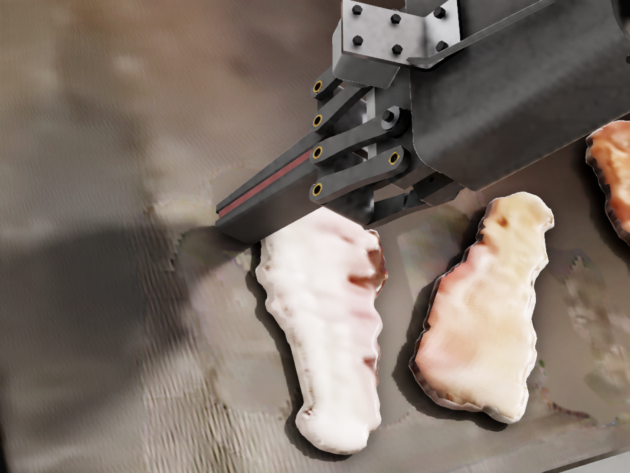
> please estimate depth for the bacon strip at (x=330, y=281)
a. 26.7 centimetres
b. 52.1 centimetres
b.
> Need depth of pixel (x=150, y=194) from the camera.
a. 89.3 centimetres
b. 55.0 centimetres
c. 33.8 centimetres
b.
> Based on this photo, what's the distance between pixel (x=329, y=164) and the bacon strip at (x=330, y=281)?
a. 10.4 centimetres
b. 7.4 centimetres
c. 14.6 centimetres
b.
